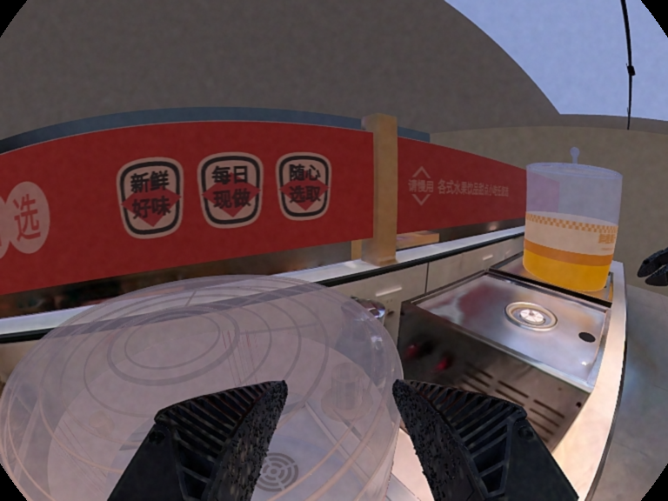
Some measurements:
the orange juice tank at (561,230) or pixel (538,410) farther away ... the orange juice tank at (561,230)
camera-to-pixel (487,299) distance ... 48.7 cm
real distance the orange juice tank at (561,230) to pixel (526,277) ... 15.1 cm
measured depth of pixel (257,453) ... 6.6 cm
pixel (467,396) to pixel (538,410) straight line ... 34.0 cm
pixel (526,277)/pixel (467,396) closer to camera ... pixel (467,396)
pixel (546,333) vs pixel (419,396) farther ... pixel (546,333)
